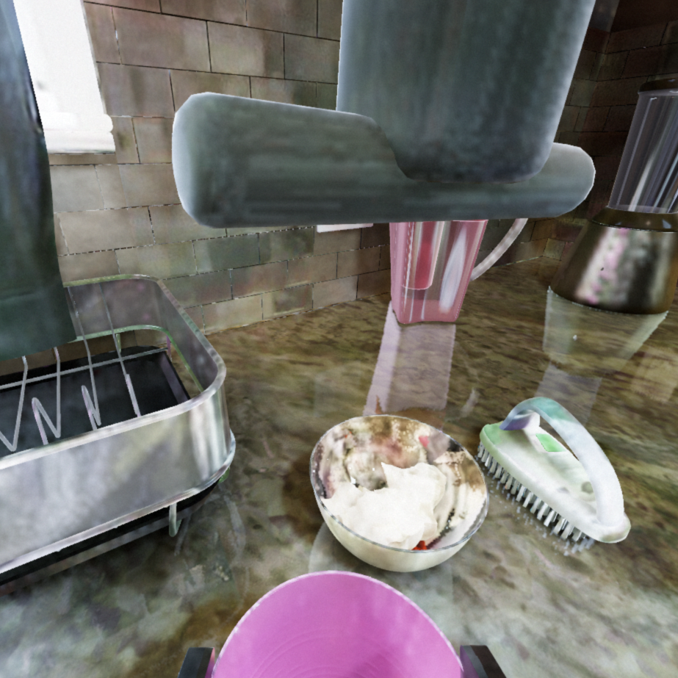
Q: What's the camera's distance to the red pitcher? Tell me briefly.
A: 58 cm from the camera.
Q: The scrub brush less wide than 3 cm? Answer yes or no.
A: no
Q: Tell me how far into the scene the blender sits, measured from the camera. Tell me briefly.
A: About 63 cm.
